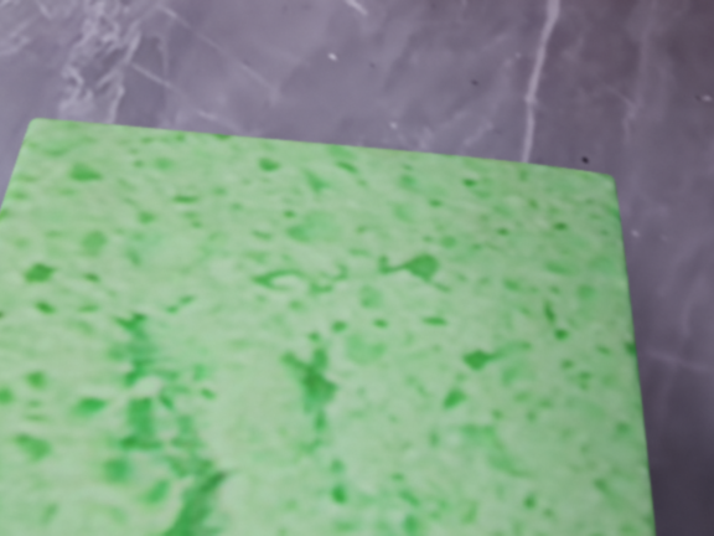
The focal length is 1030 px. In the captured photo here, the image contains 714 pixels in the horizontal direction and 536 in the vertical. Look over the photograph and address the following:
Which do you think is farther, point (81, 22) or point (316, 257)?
point (81, 22)

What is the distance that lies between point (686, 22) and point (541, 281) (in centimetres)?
15.5

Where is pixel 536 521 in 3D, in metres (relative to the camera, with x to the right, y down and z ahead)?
(0.017, 0.024, 0.098)

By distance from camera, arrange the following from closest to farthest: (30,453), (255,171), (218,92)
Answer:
1. (30,453)
2. (255,171)
3. (218,92)

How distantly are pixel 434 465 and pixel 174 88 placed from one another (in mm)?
145

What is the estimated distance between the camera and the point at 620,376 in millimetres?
107

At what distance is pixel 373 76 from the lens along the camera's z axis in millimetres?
230

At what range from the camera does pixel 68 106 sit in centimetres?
22.0

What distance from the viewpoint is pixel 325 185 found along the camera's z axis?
4.63 inches

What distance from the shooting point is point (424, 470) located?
0.100 meters

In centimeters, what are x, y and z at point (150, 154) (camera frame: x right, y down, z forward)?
(-2.4, -1.3, 11.8)

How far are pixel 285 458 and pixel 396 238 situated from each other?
0.028 metres

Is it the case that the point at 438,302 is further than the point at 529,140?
No

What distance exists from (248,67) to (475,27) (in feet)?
0.176

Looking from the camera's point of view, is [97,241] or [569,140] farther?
[569,140]

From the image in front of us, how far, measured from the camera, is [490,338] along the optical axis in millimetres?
108

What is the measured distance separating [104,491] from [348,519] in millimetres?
23

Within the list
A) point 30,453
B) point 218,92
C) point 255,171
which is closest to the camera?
point 30,453

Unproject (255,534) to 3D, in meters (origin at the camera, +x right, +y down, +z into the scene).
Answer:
(-0.009, 0.025, 0.095)

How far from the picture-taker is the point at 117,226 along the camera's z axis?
0.366ft

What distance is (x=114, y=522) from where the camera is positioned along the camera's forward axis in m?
0.094

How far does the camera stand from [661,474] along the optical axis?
19.3 centimetres
